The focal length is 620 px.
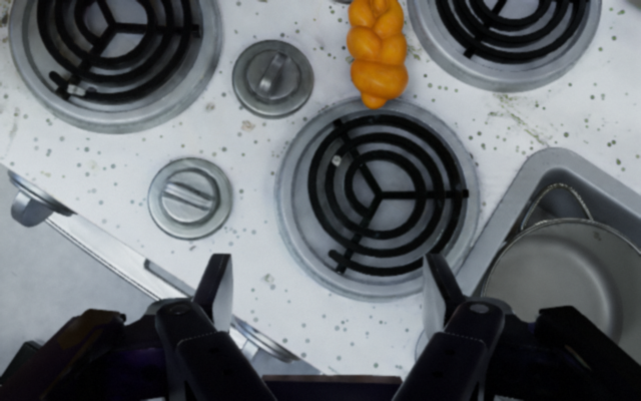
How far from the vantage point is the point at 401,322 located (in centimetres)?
39.8

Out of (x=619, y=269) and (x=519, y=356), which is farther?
(x=619, y=269)

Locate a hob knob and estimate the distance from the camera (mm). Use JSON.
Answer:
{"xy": [267, 71], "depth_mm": 392}

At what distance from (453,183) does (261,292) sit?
0.140 meters

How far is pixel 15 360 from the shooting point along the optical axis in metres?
0.881

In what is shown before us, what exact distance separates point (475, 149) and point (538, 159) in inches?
1.69

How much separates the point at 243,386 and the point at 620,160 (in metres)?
0.382

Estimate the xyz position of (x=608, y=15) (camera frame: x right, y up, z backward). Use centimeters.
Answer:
(20.3, 13.0, -43.6)

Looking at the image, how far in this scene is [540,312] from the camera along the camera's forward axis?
153mm

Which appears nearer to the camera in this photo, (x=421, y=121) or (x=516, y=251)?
(x=421, y=121)

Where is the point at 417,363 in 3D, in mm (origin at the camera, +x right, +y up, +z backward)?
(20, -33, -126)

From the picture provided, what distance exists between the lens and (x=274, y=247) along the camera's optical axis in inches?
15.69

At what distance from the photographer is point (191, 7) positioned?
0.410m

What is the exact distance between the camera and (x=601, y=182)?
41.7cm

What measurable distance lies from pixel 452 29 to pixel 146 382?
331 mm

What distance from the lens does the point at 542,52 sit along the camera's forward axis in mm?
410

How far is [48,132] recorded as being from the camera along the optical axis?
1.306 feet

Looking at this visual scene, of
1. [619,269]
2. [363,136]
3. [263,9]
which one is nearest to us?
[363,136]
